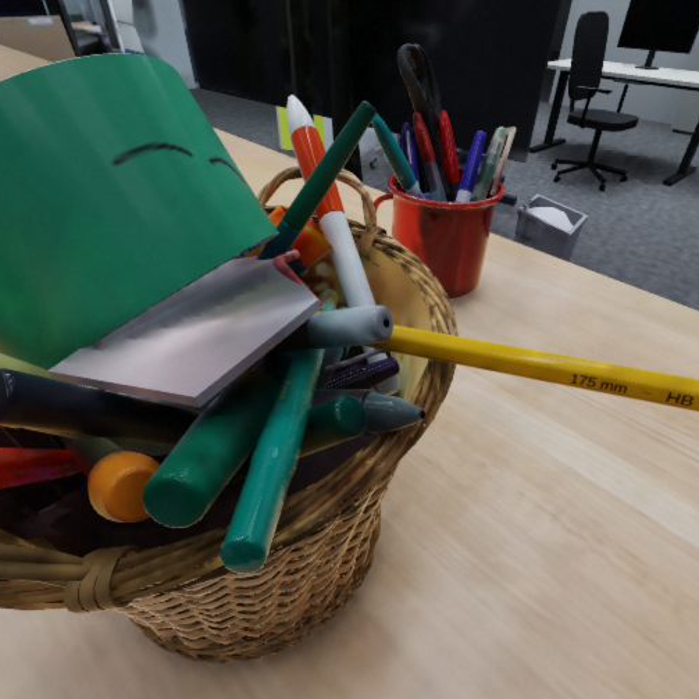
**How far back from the lens is the black scissors seen at x=428, y=99 in millimeters?**
370 mm.

**I'd like the distance from the camera to the green pen seen at x=275, y=439. (Unit: millimeters)**
78 mm.

**How far back from the dark pen seen at x=11, y=388 is the yellow pencil seen at x=403, y=338 along the optical axis in millimeters?**
45 mm.

**Tell me if the surface at x=66, y=564 is farther away than the surface at x=355, y=53.**
No.

**distance from the yellow pencil seen at x=403, y=338 to the green pen seen at x=275, y=439 in millimeters?**
52 mm.

